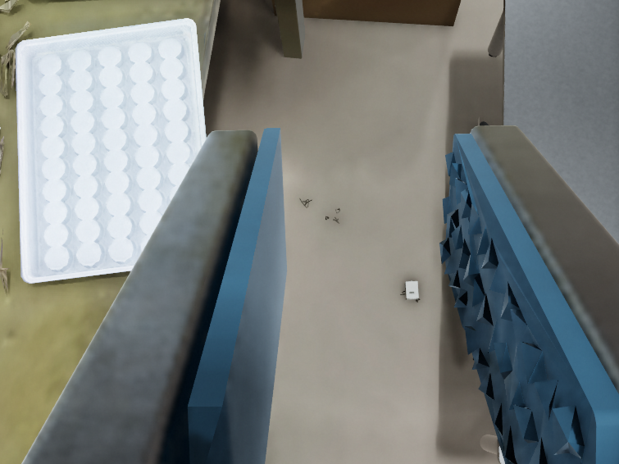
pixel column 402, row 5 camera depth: 1.10m.
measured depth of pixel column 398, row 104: 1.12m.
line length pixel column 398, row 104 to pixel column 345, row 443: 0.52m.
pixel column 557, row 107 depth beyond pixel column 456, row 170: 0.73m.
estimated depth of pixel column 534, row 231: 0.06m.
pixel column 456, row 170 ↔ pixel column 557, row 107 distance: 0.79m.
